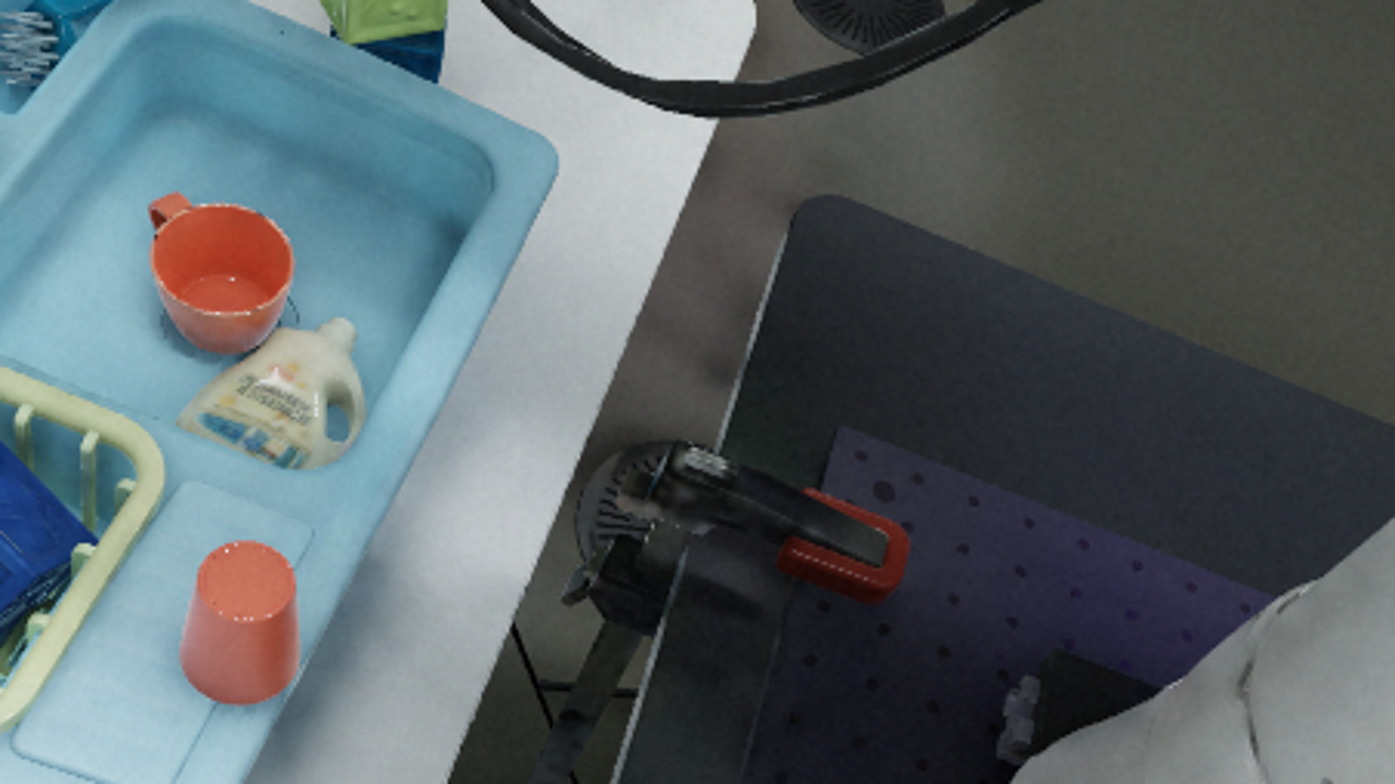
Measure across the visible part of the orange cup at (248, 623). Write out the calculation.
Actual size ≈ 3.6 cm
Edges: (185, 623), (298, 623)
Size in pixels = 298 − 185 = 113 px
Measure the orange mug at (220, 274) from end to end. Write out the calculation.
Actual size ≈ 6.4 cm
Edges: (220, 203), (220, 354)
Size in pixels = 354 − 203 = 151 px
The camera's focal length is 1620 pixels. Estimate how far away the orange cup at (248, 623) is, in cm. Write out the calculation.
Distance from the camera = focal length × actual size ÷ size in pixels = 1620 × 3.6 ÷ 113 = 51.6 cm
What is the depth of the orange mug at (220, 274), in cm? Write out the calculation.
Distance from the camera = focal length × actual size ÷ size in pixels = 1620 × 6.4 ÷ 151 = 68.7 cm
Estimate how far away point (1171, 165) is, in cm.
205.6
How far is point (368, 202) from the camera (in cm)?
76.0
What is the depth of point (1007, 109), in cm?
201.4
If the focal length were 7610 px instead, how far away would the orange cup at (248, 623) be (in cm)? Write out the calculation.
Distance from the camera = focal length × actual size ÷ size in pixels = 7610 × 3.6 ÷ 113 = 242.4 cm
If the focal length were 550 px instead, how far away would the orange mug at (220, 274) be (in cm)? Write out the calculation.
Distance from the camera = focal length × actual size ÷ size in pixels = 550 × 6.4 ÷ 151 = 23.3 cm
